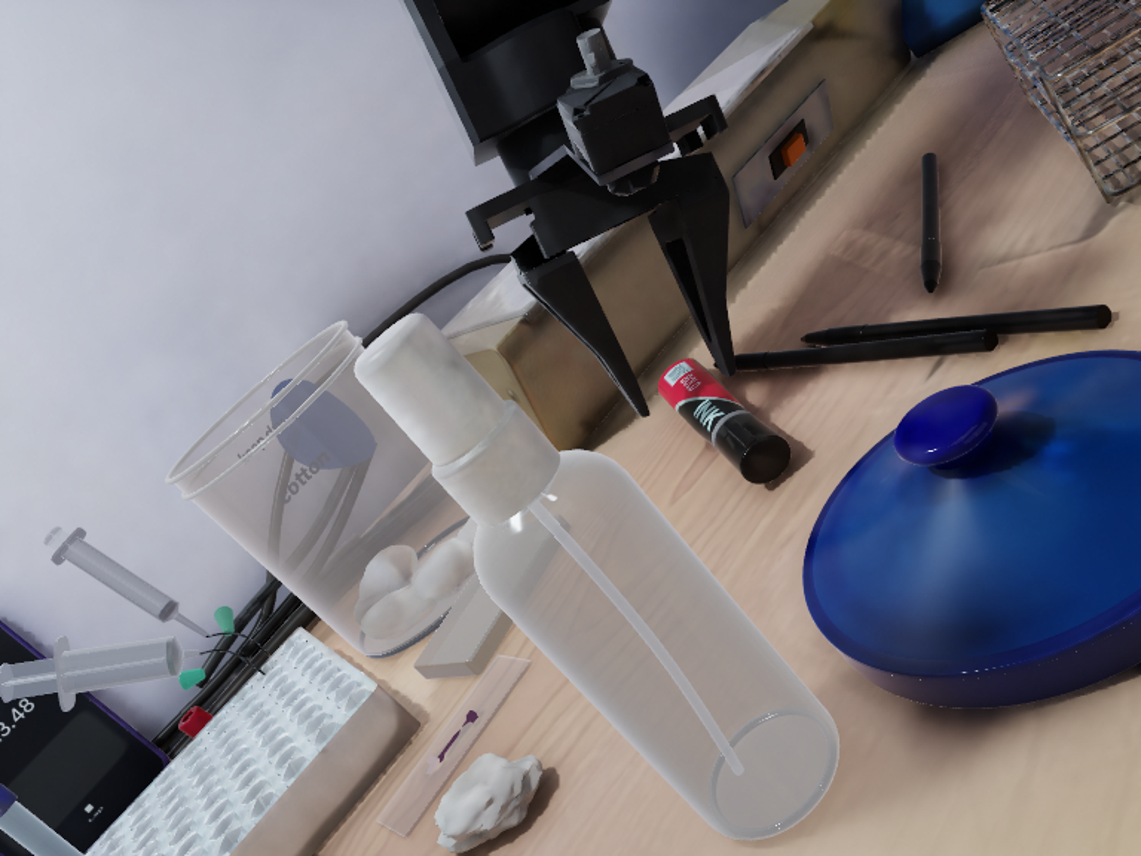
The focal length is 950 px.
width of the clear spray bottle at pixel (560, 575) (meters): 0.040
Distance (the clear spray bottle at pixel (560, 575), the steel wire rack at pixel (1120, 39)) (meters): 0.261
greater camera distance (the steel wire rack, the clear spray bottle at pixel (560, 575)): steel wire rack
